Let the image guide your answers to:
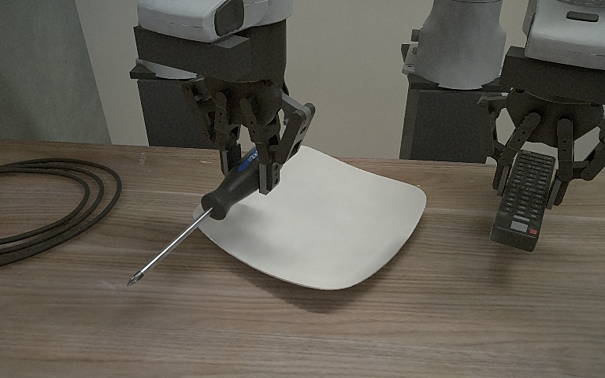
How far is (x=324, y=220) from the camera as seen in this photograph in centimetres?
56.7

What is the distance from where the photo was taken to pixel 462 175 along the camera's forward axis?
65.5cm

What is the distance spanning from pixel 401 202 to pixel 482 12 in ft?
1.377

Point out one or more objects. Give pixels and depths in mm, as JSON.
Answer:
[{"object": "black tv remote", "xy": [523, 185], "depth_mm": 532}, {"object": "coiled black cable", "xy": [31, 168], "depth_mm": 656}]

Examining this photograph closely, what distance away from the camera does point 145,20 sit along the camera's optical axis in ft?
1.190

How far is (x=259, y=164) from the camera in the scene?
1.591 ft

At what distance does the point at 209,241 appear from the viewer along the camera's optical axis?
54.4cm

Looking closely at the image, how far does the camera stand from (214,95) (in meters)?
0.470

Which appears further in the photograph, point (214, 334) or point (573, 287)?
point (573, 287)

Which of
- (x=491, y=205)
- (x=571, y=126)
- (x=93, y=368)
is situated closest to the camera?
(x=93, y=368)

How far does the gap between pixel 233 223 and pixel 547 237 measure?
1.120 feet

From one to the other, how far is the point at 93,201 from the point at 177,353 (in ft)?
0.852

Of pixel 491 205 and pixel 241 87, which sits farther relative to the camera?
pixel 491 205

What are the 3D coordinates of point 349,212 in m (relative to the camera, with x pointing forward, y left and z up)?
(0.579, -0.053, -0.027)

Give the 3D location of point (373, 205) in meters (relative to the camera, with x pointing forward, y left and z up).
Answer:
(0.583, -0.081, -0.019)

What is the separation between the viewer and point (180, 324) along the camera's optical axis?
0.450 metres

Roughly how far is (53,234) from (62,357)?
16.3 cm

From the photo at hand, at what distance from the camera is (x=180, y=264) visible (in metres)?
0.514
